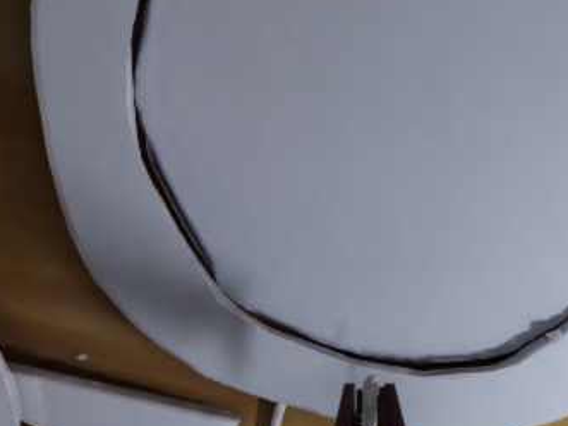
From this vantage point, how far off is the point at (239, 6)?
Roughly 149 millimetres.

how far is it the point at (510, 265) to the point at (311, 127)
It's about 95 millimetres.

Does the point at (320, 346) lie beyond 170 millimetres of the camera? Reply YES or NO.
YES.

So how far is the point at (239, 6) from the point at (320, 346)?
Roughly 142 millimetres.

From the camera's point of view, how much farther is the point at (321, 366) than the point at (510, 265)?
By about 30 millimetres.

Nearer to camera: the point at (155, 268), or the point at (311, 127)?
That's the point at (311, 127).

